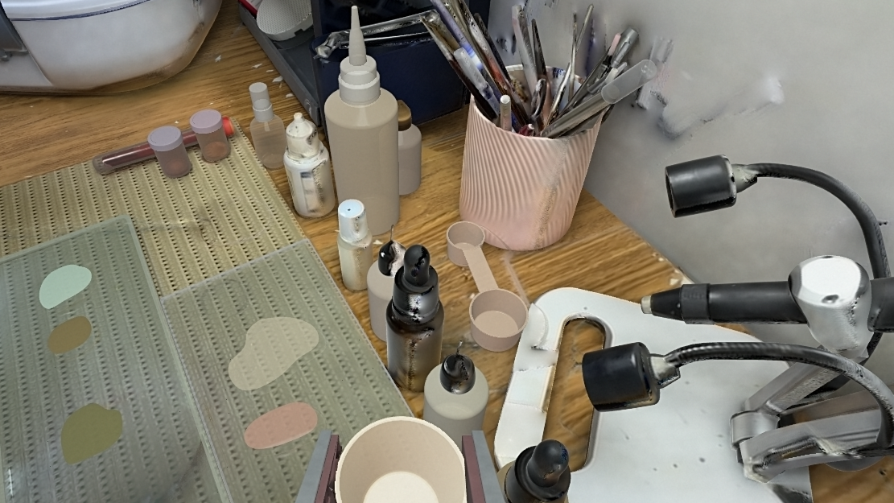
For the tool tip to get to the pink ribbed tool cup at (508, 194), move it 2 inches right, 2 inches up and 8 inches forward.
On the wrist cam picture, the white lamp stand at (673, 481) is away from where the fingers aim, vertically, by 3 inches down.
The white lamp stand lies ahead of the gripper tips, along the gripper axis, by 3 inches.
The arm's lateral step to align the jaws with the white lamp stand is 5 inches right.
